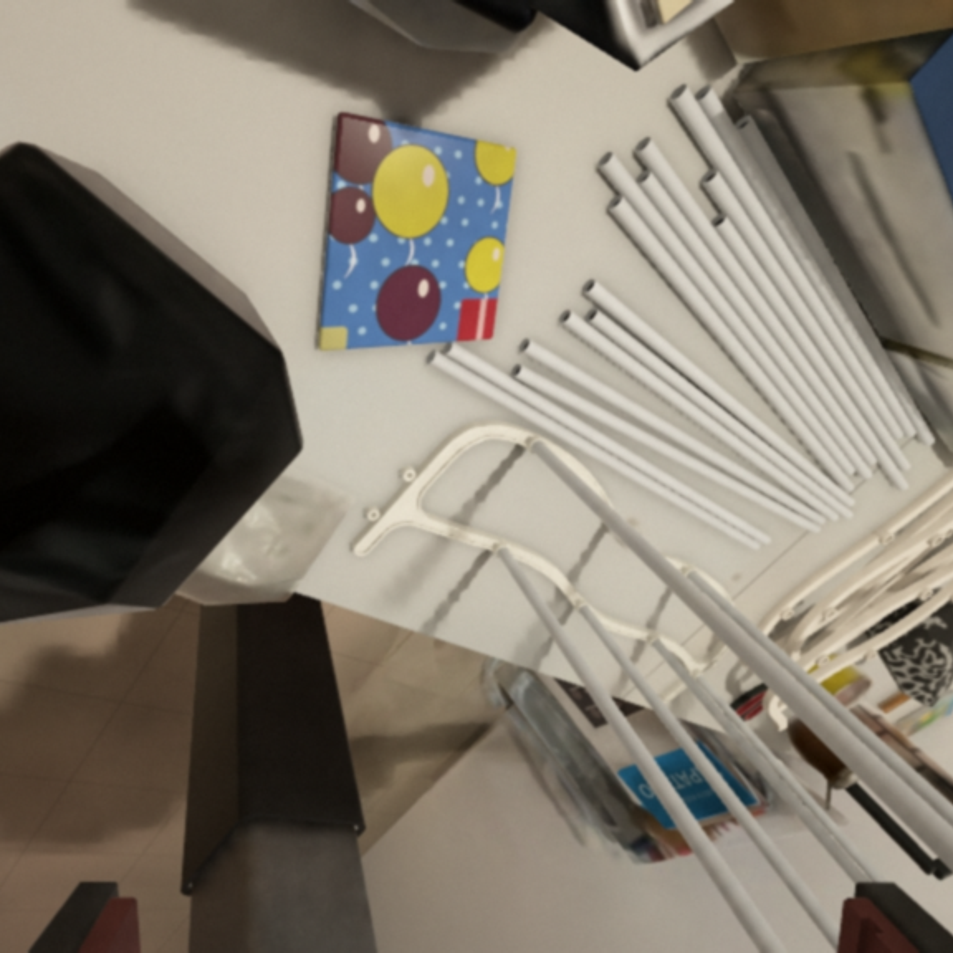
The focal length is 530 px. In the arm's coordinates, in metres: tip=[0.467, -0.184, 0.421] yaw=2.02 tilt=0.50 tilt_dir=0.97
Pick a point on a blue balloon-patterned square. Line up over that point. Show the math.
Blue balloon-patterned square: at (437, 247)
Where the gripper would land: (285, 313)
Gap right in the image: about 0.102 m
Gap up in the image: about 0.039 m
Image right, in the arm's axes = (cos(yaw), sin(yaw)) = (cos(2.02), sin(2.02)) = (-0.434, 0.901)
Image up, in the arm's axes = (-sin(yaw), cos(yaw)) = (-0.901, -0.434)
Move = gap right * image right + gap up * image up = 0.102 * (-0.434, 0.901) + 0.039 * (-0.901, -0.434) = (-0.079, 0.075) m
Target = tip + move = (0.467, -0.184) + (-0.079, 0.075) = (0.388, -0.109) m
Length of the move = sqrt((-0.079)^2 + 0.075^2) = 0.109 m
Lined up before moving (within 0.02 m)? 0.109 >= 0.02, so no
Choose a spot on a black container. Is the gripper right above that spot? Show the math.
Black container: at (58, 435)
Where the gripper would land: (285, 313)
Gap right in the image: about -0.093 m
Gap up in the image: about 0.008 m (measured in the arm's xy plane; from this camera angle, the point appears below the landing spot)
Image right, in the arm's axes = (cos(yaw), sin(yaw)) = (cos(2.02), sin(2.02)) = (-0.434, 0.901)
Image up, in the arm's axes = (-sin(yaw), cos(yaw)) = (-0.901, -0.434)
Move = gap right * image right + gap up * image up = -0.093 * (-0.434, 0.901) + 0.008 * (-0.901, -0.434) = (0.033, -0.087) m
Target = tip + move = (0.467, -0.184) + (0.033, -0.087) = (0.500, -0.271) m
Length of the move = sqrt(0.033^2 + (-0.087)^2) = 0.093 m
Lined up (within 0.02 m)? 0.093 >= 0.02, so no
